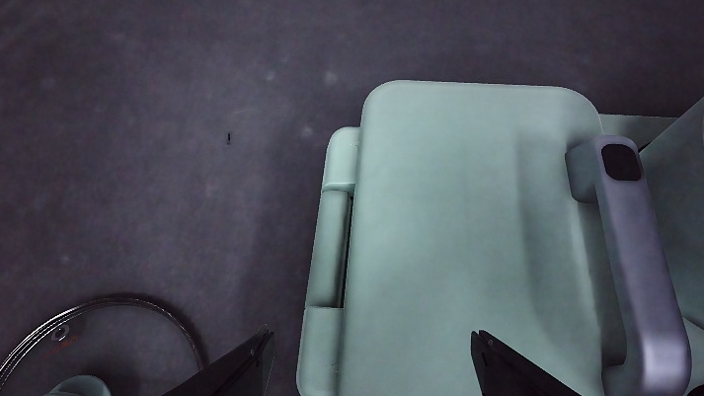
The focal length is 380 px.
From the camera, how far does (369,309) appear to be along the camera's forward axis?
0.689 ft

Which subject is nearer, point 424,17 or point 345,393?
point 345,393

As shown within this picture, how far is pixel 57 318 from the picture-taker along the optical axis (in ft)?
0.963

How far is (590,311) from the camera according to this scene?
0.667 feet

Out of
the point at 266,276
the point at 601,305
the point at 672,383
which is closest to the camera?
the point at 672,383

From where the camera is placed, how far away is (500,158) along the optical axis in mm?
246

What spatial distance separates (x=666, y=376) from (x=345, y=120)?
0.295 m

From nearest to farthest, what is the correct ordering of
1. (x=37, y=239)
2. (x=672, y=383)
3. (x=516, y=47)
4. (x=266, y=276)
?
(x=672, y=383) → (x=266, y=276) → (x=37, y=239) → (x=516, y=47)

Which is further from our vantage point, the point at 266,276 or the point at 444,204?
the point at 266,276

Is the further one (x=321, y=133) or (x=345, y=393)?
(x=321, y=133)

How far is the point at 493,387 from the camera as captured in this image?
10.4 centimetres

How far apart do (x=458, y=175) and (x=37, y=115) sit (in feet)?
1.363

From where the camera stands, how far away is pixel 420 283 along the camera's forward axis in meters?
0.214

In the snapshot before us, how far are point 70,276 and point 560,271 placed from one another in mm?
362

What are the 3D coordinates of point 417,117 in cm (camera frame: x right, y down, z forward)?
(4.5, -5.6, 26.3)

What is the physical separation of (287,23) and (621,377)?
1.405ft

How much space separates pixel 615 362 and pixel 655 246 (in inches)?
2.48

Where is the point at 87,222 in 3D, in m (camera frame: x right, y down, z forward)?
(-0.229, 0.021, 0.336)

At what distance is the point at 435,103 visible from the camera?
267mm

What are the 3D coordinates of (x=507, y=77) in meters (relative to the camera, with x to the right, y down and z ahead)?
(0.159, -0.124, 0.388)

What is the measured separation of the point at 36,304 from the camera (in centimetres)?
30.7

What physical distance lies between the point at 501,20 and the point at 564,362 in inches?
14.52

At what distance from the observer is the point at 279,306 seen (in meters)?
0.299
